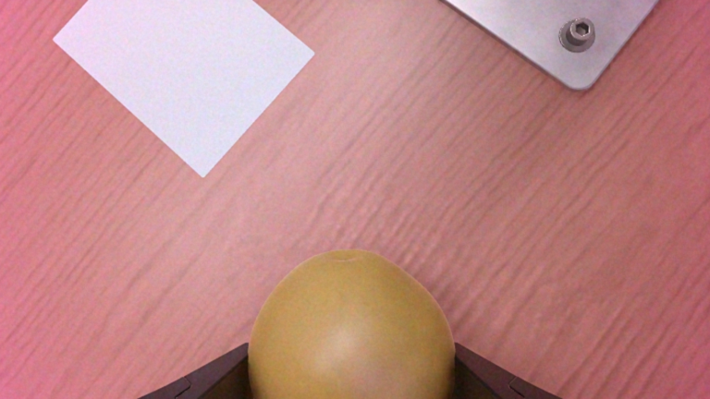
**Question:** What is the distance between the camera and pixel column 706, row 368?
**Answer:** approximately 21.8 centimeters

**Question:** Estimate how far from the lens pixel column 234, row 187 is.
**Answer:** approximately 24.4 centimeters

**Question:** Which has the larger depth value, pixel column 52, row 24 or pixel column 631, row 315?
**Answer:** pixel column 52, row 24

